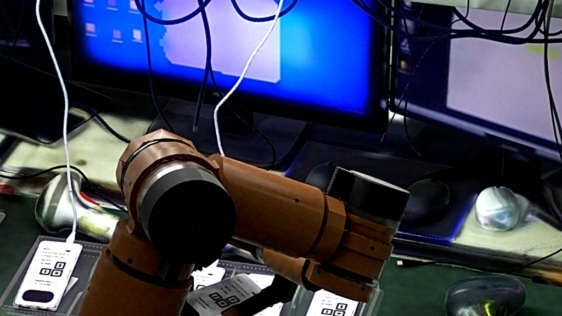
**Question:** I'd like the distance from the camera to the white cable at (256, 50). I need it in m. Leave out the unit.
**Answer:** 3.1

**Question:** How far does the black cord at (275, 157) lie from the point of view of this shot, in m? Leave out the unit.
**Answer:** 3.2

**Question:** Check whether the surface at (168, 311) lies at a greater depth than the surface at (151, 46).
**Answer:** no

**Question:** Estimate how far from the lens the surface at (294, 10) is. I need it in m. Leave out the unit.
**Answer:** 3.2

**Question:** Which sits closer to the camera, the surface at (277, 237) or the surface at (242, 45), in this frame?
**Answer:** surface at (277, 237)

